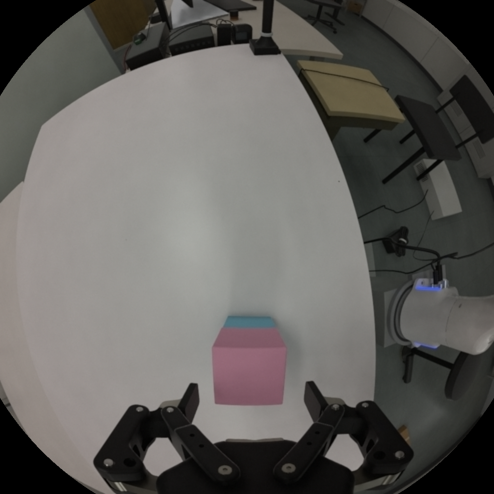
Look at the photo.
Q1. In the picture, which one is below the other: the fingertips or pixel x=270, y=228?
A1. The fingertips

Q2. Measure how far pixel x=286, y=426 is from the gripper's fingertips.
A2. 22 cm

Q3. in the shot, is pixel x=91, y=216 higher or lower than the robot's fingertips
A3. Higher

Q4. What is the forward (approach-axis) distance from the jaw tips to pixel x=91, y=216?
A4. 12 cm

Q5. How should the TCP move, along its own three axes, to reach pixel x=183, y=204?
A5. Left: 10 cm, then up: 20 cm, then forward: 12 cm

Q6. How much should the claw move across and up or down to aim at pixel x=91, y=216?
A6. Left: 29 cm, then up: 19 cm

